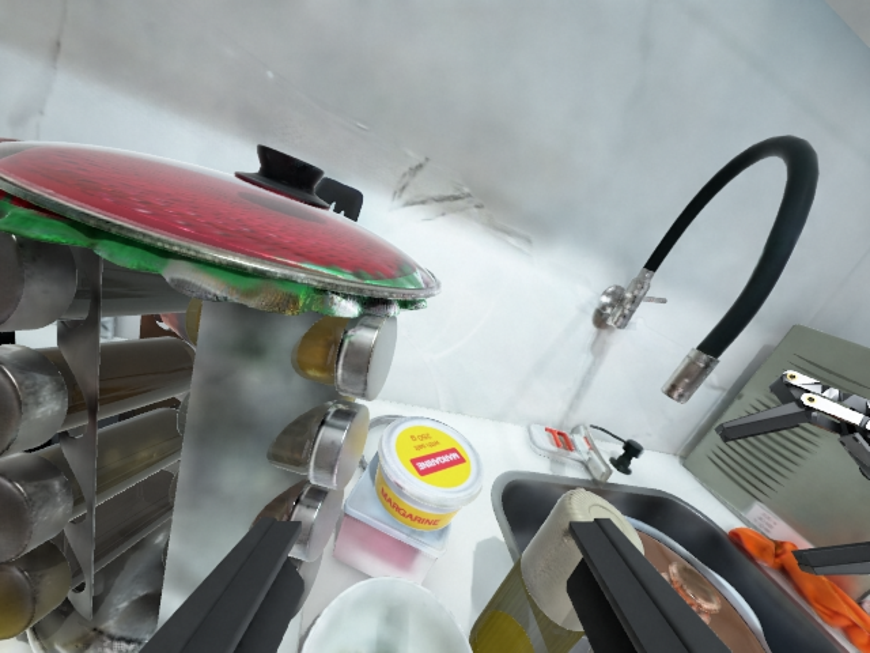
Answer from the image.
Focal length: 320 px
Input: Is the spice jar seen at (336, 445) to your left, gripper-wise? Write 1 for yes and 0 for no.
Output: 1
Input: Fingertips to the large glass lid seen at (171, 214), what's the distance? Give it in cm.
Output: 14.2cm
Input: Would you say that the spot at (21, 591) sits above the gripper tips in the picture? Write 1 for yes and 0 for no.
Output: 0
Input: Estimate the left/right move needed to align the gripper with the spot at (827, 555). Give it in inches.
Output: 10.5in to the right
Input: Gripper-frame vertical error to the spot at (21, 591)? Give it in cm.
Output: 7.3cm down
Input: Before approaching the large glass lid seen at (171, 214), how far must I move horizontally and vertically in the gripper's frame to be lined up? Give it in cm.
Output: 9.4cm to the left; 10.4cm up
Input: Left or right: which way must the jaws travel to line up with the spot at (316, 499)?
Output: left
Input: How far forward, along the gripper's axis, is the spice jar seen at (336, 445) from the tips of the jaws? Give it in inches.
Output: 2.2in
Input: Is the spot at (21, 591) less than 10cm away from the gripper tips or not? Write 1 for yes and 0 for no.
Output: 0
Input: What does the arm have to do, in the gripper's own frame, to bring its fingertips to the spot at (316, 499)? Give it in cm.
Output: 6.9cm to the left; 4.3cm down; 7.7cm forward
